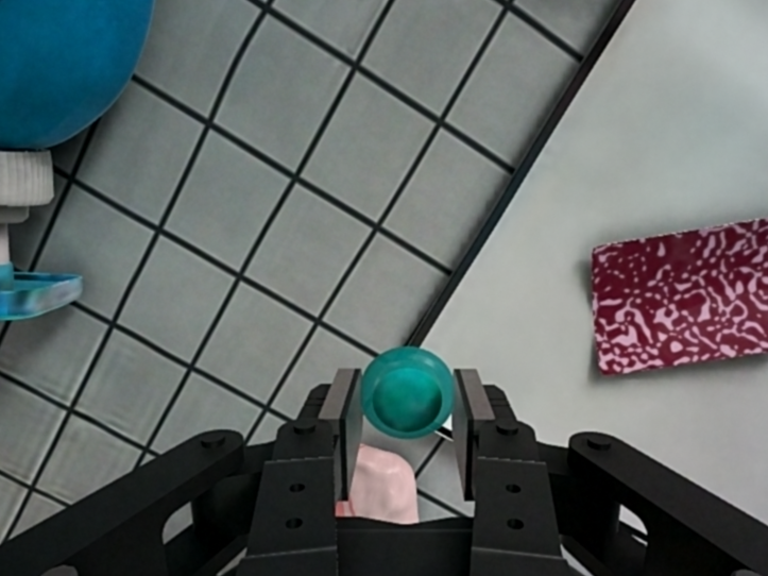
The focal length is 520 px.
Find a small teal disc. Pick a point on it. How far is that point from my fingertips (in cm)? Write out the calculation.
Where the fingertips would meet: at (407, 407), depth ~ 15.3 cm
Small teal disc: at (415, 383), depth ~ 14.9 cm
Forward = object depth - fingertip depth = 14.9 - 15.3 = -0.4 cm
Right of the fingertips ~ 0.3 cm
Down from the fingertips ~ -0.8 cm
Distance = sqrt(forward**2 + right**2 + down**2) = sqrt((-0.4)**2 + 0.3**2 + (-0.8)**2) = 0.9 cm
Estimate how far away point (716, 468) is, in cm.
23.7
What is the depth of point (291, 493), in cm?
8.2
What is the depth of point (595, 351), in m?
0.221
